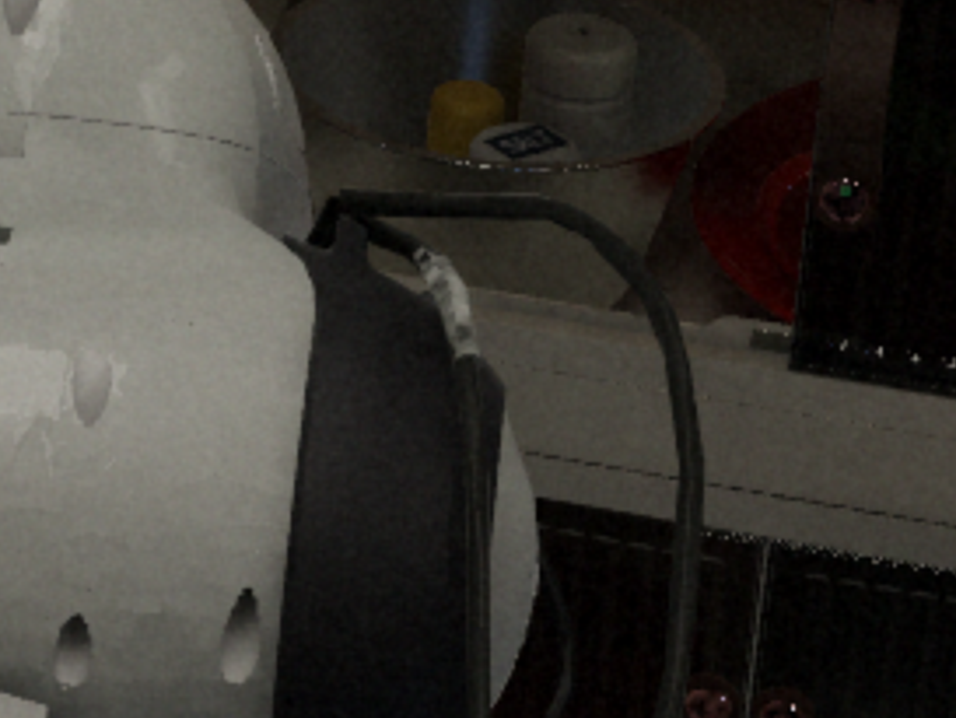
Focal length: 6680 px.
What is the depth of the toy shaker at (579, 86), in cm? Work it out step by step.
Real span ≈ 3.7 cm
Edge pixels: (522, 80), (633, 92)
Span in the image = sqrt((633 - 522)^2 + (92 - 80)^2) = 112 px
Depth = focal length * real span / span in the image = 6680 * 3.7 / 112 = 220.7 cm
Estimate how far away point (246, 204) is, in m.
1.36
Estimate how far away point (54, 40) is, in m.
1.35
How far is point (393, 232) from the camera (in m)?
1.33
